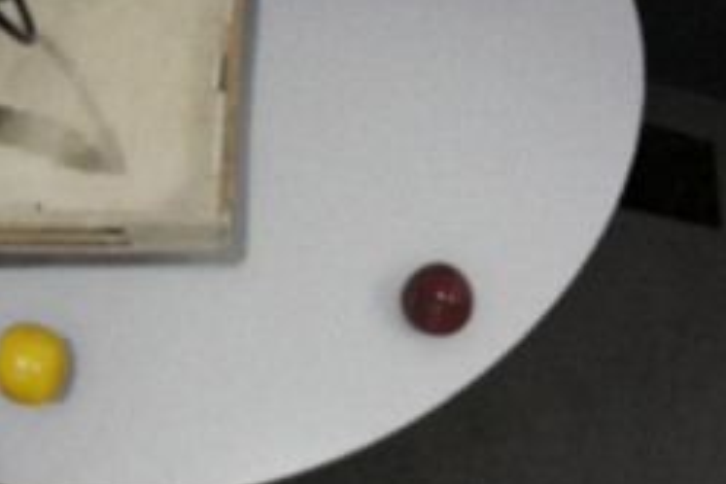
I'd like to know the width of the dark red plum.
Answer:
5.4 cm
Quick check: how far is the dark red plum at x=444, y=293 from the wooden tray at x=129, y=45?
Answer:
31.7 cm
